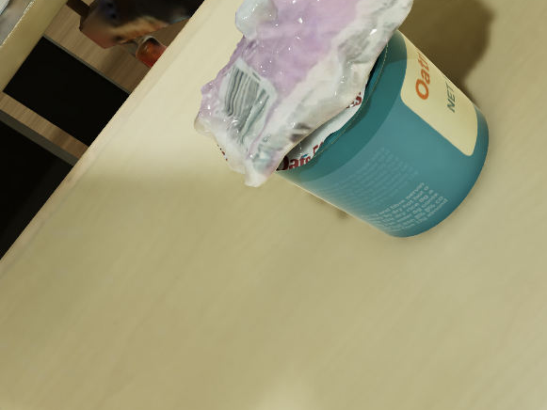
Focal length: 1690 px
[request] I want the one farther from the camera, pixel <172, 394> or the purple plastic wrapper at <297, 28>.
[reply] Pixel <172, 394>
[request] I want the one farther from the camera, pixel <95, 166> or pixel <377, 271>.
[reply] Pixel <95, 166>
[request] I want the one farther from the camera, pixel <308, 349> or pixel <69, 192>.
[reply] Pixel <69, 192>
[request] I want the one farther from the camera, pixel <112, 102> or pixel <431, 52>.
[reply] Pixel <112, 102>
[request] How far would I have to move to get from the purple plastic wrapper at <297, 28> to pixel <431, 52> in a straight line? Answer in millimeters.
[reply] Around 147 mm
